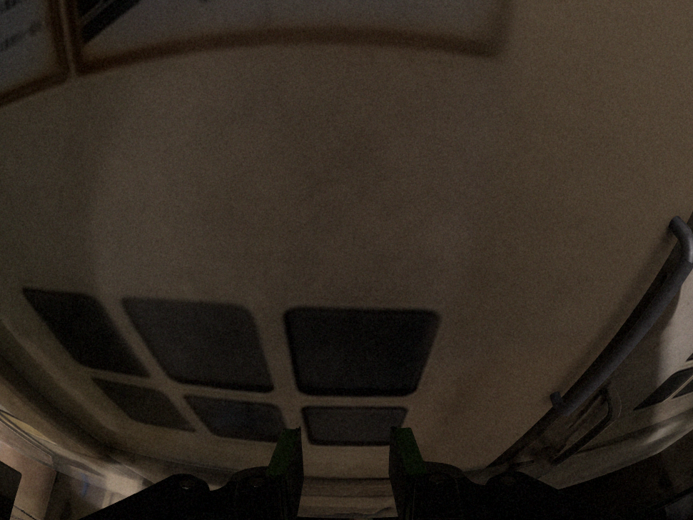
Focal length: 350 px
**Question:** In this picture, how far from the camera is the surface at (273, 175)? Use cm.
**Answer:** 12.8 cm.

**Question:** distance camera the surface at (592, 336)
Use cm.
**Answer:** 20.3 cm.

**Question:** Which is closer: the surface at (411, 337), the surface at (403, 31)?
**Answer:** The surface at (403, 31).

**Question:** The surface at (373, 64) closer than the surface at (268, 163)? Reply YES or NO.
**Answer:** YES.

